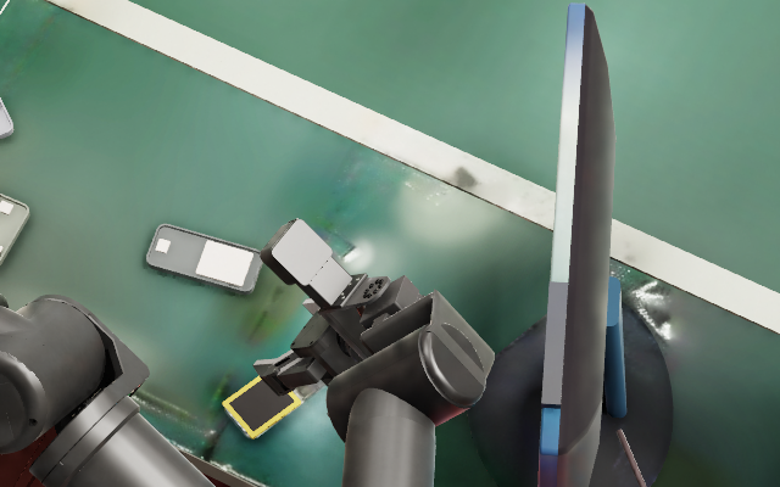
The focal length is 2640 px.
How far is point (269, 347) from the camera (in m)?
2.663
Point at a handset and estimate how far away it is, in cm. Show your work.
Location: (190, 262)
Opposite edges: (151, 244), (258, 274)
Size in pixels = √((258 - 151)² + (274 - 244)²) = 111 px
Physical size ≈ 11.4 cm
Distance = focal length × physical size / size in pixels = 2640 × 11.4 / 111 = 271.1 cm
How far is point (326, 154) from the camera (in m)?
2.771
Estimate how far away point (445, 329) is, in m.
2.193
